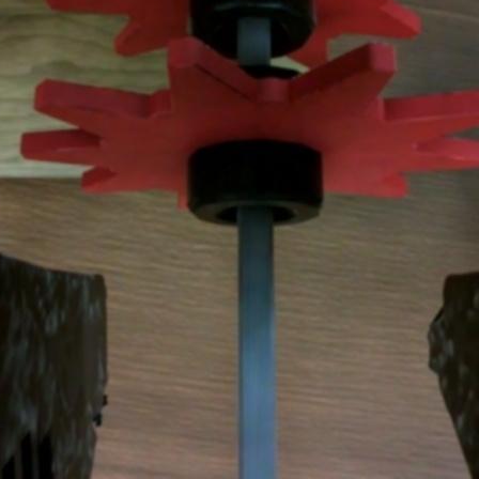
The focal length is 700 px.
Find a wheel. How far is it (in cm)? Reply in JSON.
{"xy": [238, 120], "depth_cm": 10.6}
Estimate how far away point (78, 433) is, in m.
0.08
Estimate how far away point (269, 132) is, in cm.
11.1
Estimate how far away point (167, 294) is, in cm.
18.9
